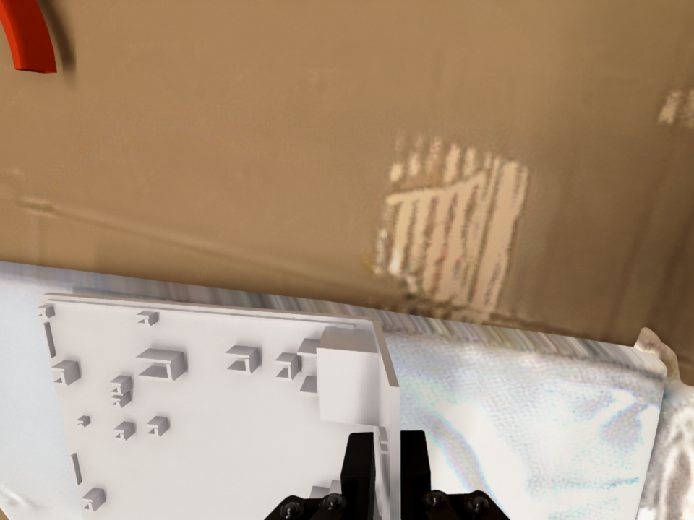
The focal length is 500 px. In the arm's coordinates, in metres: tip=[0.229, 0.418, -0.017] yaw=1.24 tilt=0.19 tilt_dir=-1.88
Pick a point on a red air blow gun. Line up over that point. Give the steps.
Red air blow gun: at (27, 50)
Spot straight below the gripper: (407, 390)
Offset right in the image: about -0.129 m
Offset up in the image: about 0.119 m
Image right, in the arm's axes = (cos(yaw), sin(yaw)) = (cos(1.24), sin(1.24)) = (0.325, 0.946)
Image up, in the arm's axes = (-sin(yaw), cos(yaw)) = (-0.946, 0.325)
Move = offset right * image right + offset up * image up = -0.129 * (0.325, 0.946) + 0.119 * (-0.946, 0.325) = (-0.154, -0.083) m
Goal = tip + move = (0.229, 0.418) + (-0.154, -0.083) = (0.075, 0.335) m
Length of the move = sqrt((-0.154)^2 + (-0.083)^2) = 0.175 m
Lined up to begin with (within 0.02 m)? 0.175 >= 0.02, so no
